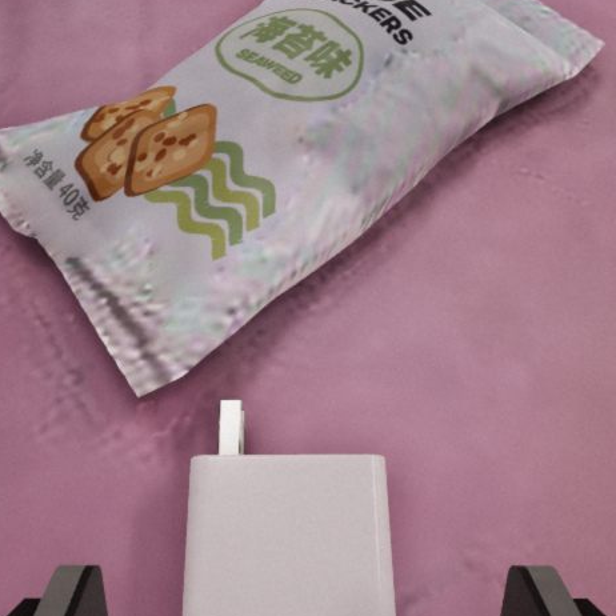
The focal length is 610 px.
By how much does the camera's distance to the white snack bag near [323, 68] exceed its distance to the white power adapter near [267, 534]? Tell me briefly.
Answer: Approximately 4.2 cm.
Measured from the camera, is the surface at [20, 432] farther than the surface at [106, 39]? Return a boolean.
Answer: false
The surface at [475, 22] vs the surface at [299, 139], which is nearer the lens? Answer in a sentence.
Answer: The surface at [299, 139] is closer.
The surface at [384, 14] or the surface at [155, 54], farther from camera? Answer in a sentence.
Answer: That's the surface at [155, 54].
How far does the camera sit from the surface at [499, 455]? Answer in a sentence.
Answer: The surface at [499, 455] sits about 18.3 cm away.
